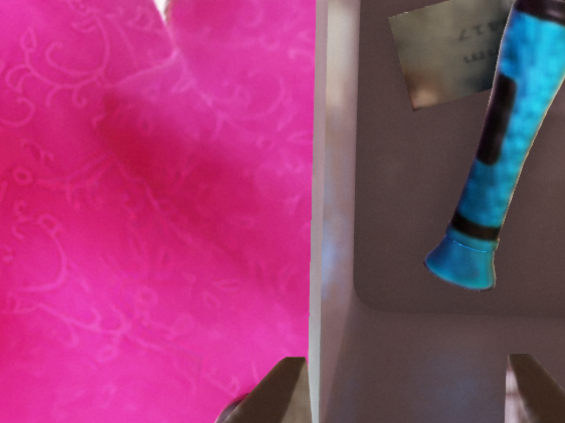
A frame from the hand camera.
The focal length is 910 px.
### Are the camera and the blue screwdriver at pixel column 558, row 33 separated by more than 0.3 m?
No.

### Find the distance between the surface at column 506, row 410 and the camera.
About 11.5 cm.

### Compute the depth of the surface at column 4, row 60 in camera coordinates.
About 23.0 cm.

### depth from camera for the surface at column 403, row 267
About 22.5 cm.

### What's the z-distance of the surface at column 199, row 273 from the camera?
About 23.7 cm.

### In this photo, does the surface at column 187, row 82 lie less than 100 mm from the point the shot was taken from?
No.

